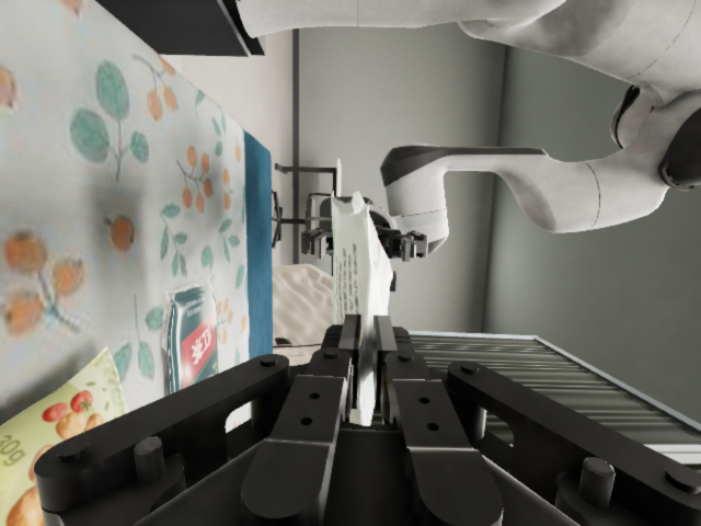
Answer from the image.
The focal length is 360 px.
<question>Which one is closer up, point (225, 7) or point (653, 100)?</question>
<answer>point (225, 7)</answer>
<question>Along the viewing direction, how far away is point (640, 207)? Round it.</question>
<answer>53 centimetres</answer>
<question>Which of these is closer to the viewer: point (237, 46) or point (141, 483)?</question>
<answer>point (141, 483)</answer>
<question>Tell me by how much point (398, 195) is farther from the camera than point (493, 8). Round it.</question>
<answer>17 centimetres</answer>
